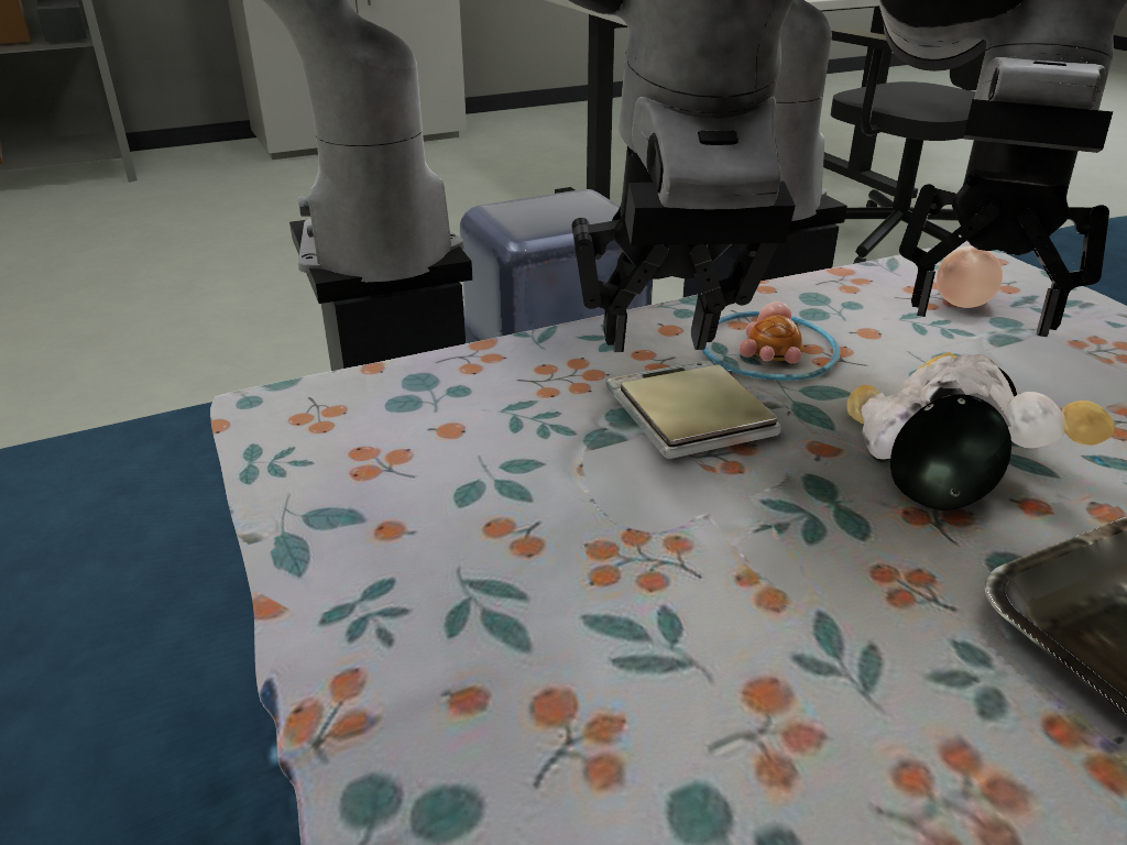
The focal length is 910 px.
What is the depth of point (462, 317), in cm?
103.2
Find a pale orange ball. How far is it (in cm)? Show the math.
Location: (964, 271)
Opposite edges: (969, 246), (969, 307)
Apparent size = 307 - 246 = 61 px
Physical size ≈ 6.2 cm
Distance from the camera = focal length * physical size / apparent size = 910 * 6.2 / 61 = 92.5 cm
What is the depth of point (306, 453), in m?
0.727
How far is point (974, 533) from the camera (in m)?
0.643
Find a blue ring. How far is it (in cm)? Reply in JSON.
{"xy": [819, 329], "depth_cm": 90.4}
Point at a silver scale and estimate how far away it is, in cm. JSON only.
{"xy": [722, 416], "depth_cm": 74.3}
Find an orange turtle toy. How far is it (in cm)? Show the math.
Location: (775, 339)
Opposite edges: (746, 328), (800, 333)
Apparent size = sqrt((800 - 746)^2 + (333 - 328)^2) = 54 px
Physical size ≈ 5.4 cm
Distance from the camera = focal length * physical size / apparent size = 910 * 5.4 / 54 = 91.0 cm
